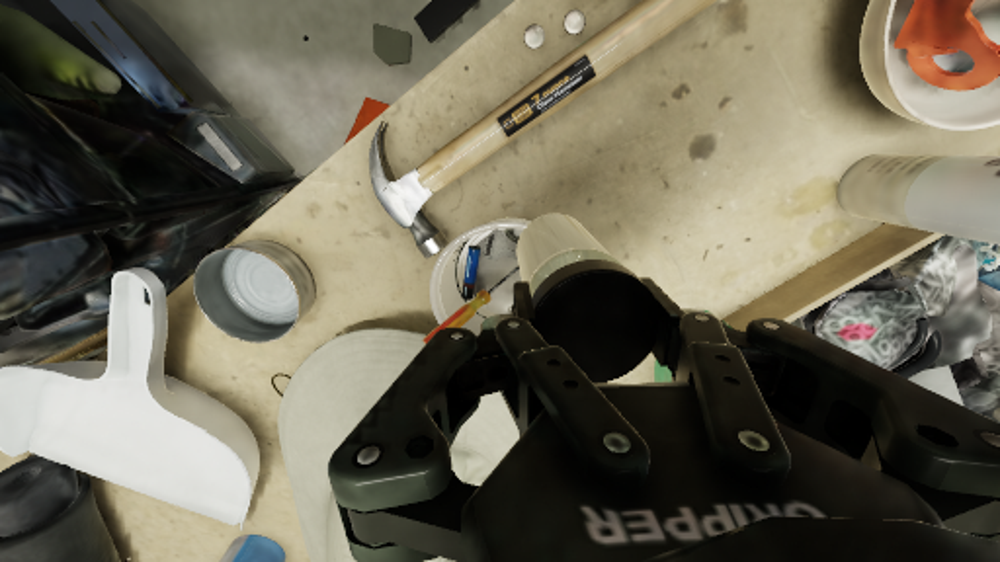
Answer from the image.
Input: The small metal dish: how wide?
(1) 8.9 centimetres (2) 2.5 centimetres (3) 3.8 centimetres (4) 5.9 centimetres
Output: 1
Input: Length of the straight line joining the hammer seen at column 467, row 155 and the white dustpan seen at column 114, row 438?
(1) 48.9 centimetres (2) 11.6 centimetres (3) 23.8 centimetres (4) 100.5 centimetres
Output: 1
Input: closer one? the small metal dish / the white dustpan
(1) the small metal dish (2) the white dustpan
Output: 1
